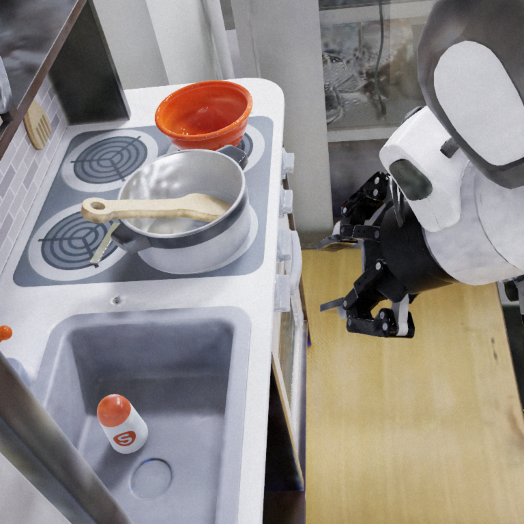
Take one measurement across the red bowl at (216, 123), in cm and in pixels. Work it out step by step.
Physical size ≈ 10.8 cm
Opposite edges: (155, 115), (249, 115)
Apparent size = 249 − 155 = 94 px
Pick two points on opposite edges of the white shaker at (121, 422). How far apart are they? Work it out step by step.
Physical size ≈ 3.2 cm
Opposite edges: (105, 432), (138, 414)
Apparent size = √((138 − 105)² + (432 − 414)²) = 38 px
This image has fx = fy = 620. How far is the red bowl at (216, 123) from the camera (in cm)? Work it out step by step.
Distance = focal length × physical size / apparent size = 620 × 10.8 / 94 = 71.2 cm
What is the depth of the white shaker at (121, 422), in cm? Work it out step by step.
Distance = focal length × physical size / apparent size = 620 × 3.2 / 38 = 52.2 cm
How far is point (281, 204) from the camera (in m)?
0.719
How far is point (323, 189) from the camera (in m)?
1.325
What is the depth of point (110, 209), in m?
0.562
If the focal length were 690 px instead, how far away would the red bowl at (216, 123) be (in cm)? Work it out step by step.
Distance = focal length × physical size / apparent size = 690 × 10.8 / 94 = 79.3 cm
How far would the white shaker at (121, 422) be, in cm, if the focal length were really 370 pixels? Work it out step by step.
Distance = focal length × physical size / apparent size = 370 × 3.2 / 38 = 31.2 cm
